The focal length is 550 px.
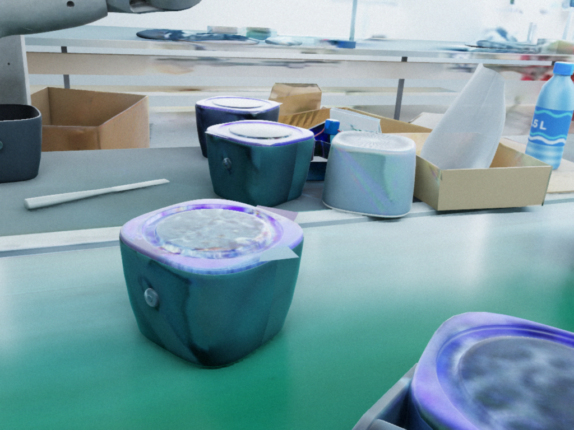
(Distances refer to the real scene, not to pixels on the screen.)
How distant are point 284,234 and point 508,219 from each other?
0.515 metres

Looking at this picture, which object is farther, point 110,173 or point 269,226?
point 110,173

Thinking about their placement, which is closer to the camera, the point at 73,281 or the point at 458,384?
the point at 458,384

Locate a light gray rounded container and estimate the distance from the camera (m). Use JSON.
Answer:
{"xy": [371, 185], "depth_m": 0.802}

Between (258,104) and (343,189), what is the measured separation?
318mm

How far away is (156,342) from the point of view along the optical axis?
0.493 meters

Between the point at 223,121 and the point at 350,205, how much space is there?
1.047 feet

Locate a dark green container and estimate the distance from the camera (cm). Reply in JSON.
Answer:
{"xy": [249, 175], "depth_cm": 79.3}

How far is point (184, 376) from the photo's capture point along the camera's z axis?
46.2 cm

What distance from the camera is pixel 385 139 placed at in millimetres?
856

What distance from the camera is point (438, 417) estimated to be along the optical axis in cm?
27.2

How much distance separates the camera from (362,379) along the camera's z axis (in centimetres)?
47.3

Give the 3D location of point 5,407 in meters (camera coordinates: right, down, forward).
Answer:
(-0.213, 0.146, 0.415)

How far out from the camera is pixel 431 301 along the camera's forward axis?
1.997 ft

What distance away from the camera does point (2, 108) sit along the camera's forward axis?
92.8 cm

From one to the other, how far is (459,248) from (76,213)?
530mm

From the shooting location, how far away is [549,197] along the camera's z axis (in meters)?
0.963

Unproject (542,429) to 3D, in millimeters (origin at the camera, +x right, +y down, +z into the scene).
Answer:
(124, 105, 267)

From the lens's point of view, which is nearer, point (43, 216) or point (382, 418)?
point (382, 418)
